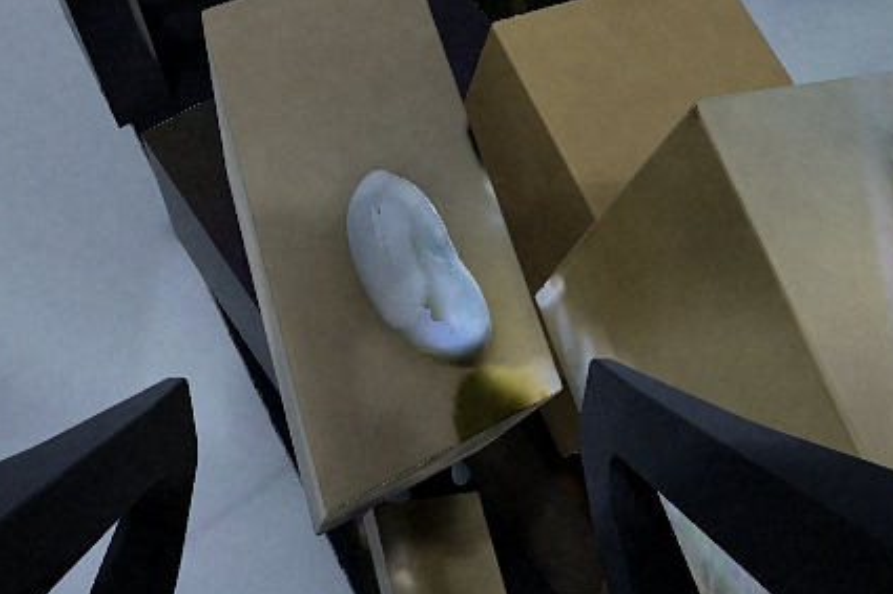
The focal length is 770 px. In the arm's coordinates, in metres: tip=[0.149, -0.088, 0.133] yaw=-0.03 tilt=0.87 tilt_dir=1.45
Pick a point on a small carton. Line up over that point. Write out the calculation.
Small carton: pixel (446, 542)
Spot straight below the gripper: (346, 485)
Offset right in the image ~ 0.056 m
Offset up in the image ~ -0.005 m
Image right, in the arm's axes = (cos(yaw), sin(yaw)) = (cos(-0.03), sin(-0.03)) = (1.000, -0.030)
Image up, in the arm's axes = (-sin(yaw), cos(yaw)) = (0.030, 1.000)
Move = offset right * image right + offset up * image up = 0.056 * (1.000, -0.030) + (-0.005) * (0.030, 1.000) = (0.056, -0.007) m
Target = tip + move = (0.149, -0.088) + (0.056, -0.007) = (0.205, -0.095) m
Length of the move = sqrt(0.056**2 + (-0.007)**2) = 0.056 m
Lined up before moving (within 0.02 m)? 0.056 >= 0.02, so no
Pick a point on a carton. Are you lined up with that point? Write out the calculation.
Carton: pixel (305, 82)
Spot straight below the gripper: (346, 485)
Offset right in the image ~ -0.015 m
Offset up in the image ~ 0.125 m
Image right, in the arm's axes = (cos(yaw), sin(yaw)) = (cos(-0.03), sin(-0.03)) = (1.000, -0.030)
Image up, in the arm's axes = (-sin(yaw), cos(yaw)) = (0.030, 1.000)
Move = offset right * image right + offset up * image up = -0.015 * (1.000, -0.030) + 0.125 * (0.030, 1.000) = (-0.011, 0.125) m
Target = tip + move = (0.149, -0.088) + (-0.011, 0.125) = (0.138, 0.037) m
Length of the move = sqrt((-0.011)**2 + 0.125**2) = 0.125 m
Lined up (within 0.02 m)? 0.125 >= 0.02, so no
